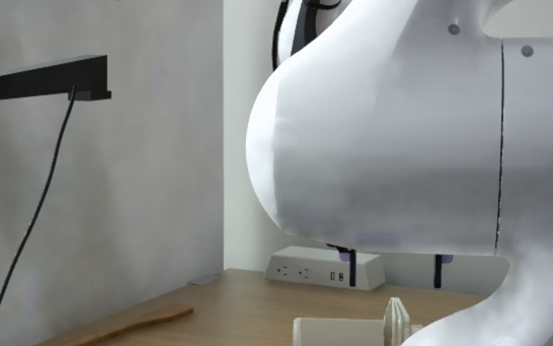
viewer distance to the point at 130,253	1.56 metres
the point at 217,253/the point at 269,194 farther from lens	the point at 217,253
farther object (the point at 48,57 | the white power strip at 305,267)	the white power strip at 305,267
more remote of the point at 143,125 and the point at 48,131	the point at 143,125
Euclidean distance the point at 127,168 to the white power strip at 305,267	0.37 metres
